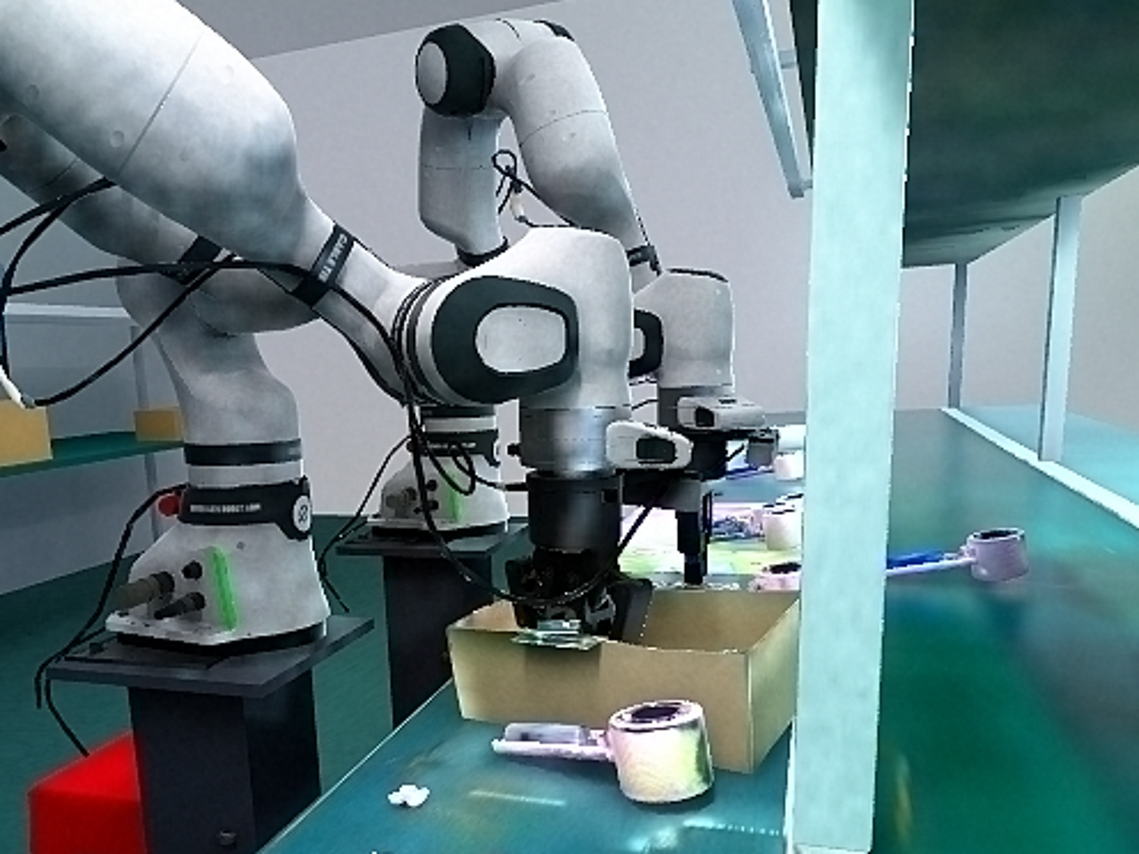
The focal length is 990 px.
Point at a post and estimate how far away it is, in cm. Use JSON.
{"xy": [859, 5], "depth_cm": 47.5}
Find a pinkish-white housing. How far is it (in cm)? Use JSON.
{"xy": [1013, 559], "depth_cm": 115.3}
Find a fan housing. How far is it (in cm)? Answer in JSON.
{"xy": [673, 770], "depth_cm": 61.5}
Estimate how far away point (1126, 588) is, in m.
1.114
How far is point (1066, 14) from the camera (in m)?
0.883
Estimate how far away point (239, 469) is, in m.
0.908
